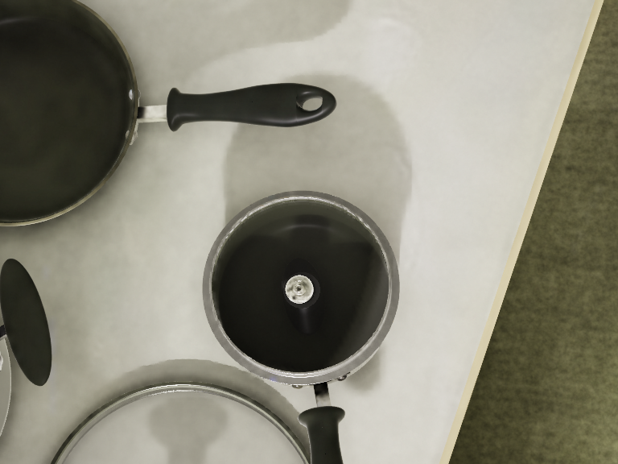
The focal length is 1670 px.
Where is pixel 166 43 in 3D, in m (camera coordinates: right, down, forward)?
(-0.121, -0.160, 1.415)

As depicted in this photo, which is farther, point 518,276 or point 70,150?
point 518,276

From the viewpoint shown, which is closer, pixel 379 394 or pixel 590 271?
pixel 379 394

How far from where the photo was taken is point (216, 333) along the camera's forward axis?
1.284 metres

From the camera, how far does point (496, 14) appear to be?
1405 millimetres

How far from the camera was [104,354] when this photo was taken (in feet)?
4.454

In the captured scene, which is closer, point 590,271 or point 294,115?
point 294,115

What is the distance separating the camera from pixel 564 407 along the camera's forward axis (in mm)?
1777

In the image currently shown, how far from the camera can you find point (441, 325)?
1349 mm

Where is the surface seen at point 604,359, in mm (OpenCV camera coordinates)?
(317, 137, 1786)

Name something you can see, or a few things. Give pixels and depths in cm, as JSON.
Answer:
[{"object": "small glass lid", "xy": [337, 295], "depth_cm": 130.0}]

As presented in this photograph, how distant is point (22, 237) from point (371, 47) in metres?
0.332

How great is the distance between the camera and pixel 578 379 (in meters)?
1.783

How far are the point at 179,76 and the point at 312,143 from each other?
128 millimetres

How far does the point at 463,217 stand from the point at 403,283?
0.074 m

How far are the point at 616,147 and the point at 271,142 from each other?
1.906 feet

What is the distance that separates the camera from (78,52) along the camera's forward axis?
141.4cm

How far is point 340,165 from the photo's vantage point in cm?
138.3
